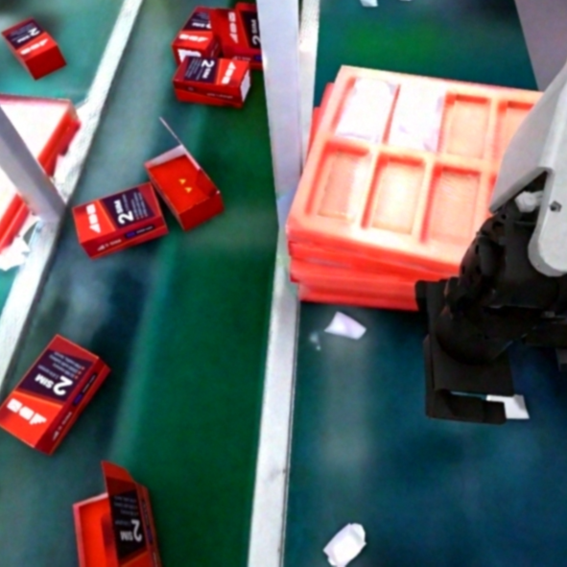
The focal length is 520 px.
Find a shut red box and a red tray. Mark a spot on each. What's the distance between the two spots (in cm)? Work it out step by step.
Shut red box: at (61, 376), depth ≈ 73.6 cm
Red tray: at (393, 205), depth ≈ 70.4 cm
Difference in the image plane ≈ 52.2 cm
Depth difference = 73.6 − 70.4 = 3.2 cm
Distance = √(difference in the image plane² + depth difference²) = √(52.2² + 3.2²) = 52.3 cm
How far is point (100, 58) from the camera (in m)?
1.188
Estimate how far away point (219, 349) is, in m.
0.794
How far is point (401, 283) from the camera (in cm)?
70.8
